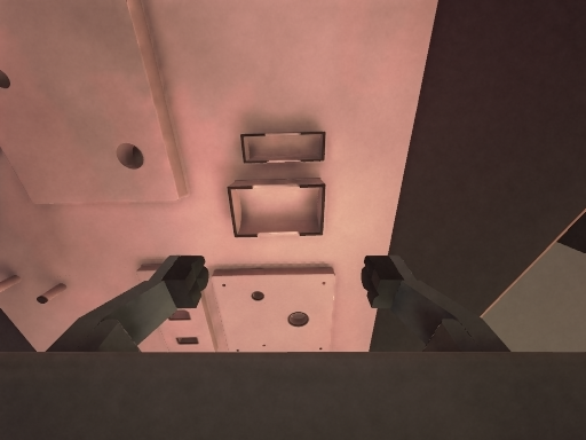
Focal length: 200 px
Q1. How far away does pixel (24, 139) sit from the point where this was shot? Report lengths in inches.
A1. 4.9 in

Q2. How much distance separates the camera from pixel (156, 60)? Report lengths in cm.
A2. 12.0 cm

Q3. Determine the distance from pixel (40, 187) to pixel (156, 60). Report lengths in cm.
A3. 12.0 cm

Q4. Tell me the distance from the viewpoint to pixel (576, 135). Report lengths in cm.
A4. 14.4 cm

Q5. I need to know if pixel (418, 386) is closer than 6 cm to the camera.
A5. yes

